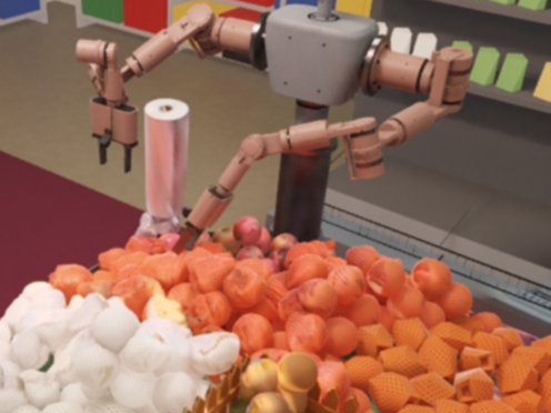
The estimated depth of the netted fruit seen at x=130, y=290 from the camera is 1.72 metres.
The width of the red apple seen at x=246, y=237 is 0.08 metres.
Looking through the camera, the red apple seen at x=246, y=237 is about 2.10 metres away.
